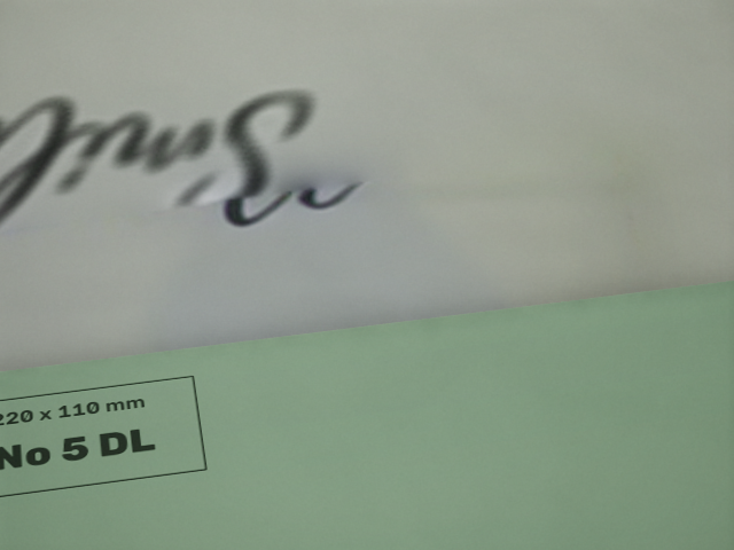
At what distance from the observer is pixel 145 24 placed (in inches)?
19.46

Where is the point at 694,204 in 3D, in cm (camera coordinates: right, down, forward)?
(7.2, -1.6, 44.8)

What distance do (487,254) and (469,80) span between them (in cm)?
5.9

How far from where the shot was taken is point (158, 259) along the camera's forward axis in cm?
43.6

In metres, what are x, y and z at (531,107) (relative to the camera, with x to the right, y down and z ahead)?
(0.038, -0.039, 0.471)

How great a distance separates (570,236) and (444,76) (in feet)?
0.200

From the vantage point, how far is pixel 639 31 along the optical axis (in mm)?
491

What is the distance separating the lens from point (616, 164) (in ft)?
1.500

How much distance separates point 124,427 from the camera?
39.0cm

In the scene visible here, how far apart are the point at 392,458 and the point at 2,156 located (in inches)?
5.17

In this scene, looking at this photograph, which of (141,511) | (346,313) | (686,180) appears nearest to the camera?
(141,511)

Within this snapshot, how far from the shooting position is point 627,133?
465 mm

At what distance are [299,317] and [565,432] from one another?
0.066m

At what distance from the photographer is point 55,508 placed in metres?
0.377

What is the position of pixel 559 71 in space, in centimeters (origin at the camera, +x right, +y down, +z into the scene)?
(4.6, -4.8, 48.1)

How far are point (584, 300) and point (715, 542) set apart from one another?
2.60 inches

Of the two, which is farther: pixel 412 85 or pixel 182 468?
pixel 412 85

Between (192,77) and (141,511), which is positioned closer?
(141,511)

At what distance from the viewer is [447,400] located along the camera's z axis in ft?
1.296

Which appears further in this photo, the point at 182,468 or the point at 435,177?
the point at 435,177

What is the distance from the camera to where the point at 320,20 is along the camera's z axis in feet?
1.625

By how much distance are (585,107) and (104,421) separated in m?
0.146

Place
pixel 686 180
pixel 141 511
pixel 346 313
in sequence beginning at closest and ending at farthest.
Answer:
pixel 141 511
pixel 346 313
pixel 686 180
